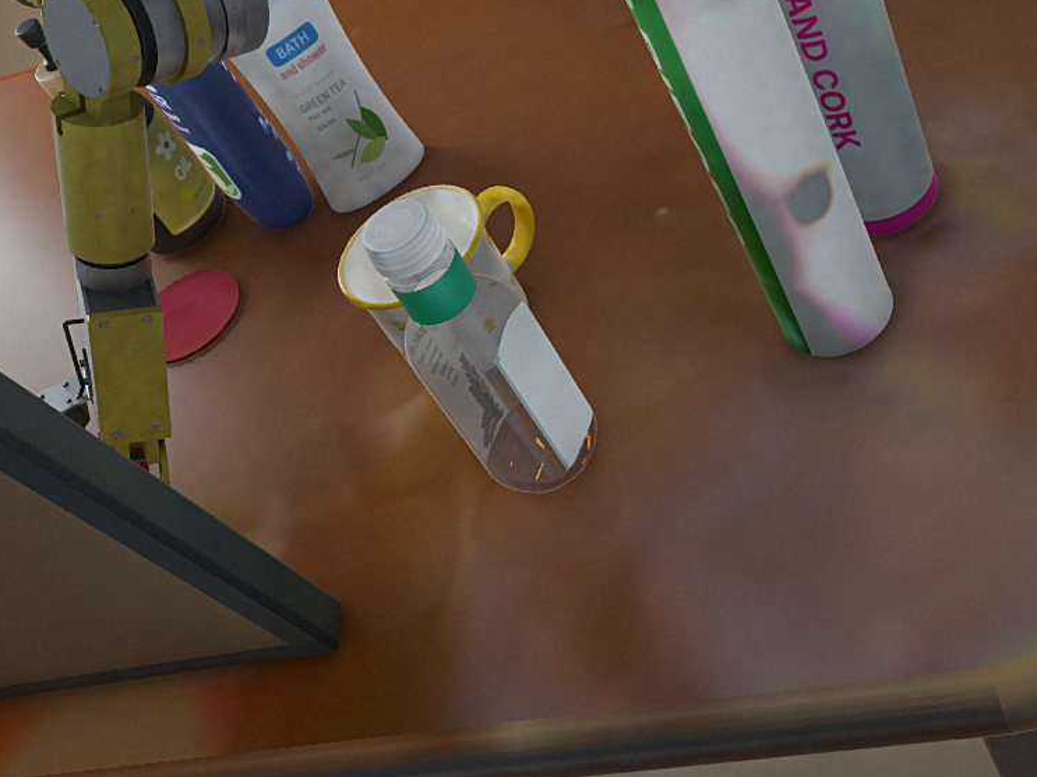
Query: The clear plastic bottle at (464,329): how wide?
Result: 72 mm
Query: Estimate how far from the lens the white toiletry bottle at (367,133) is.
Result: 1125 mm
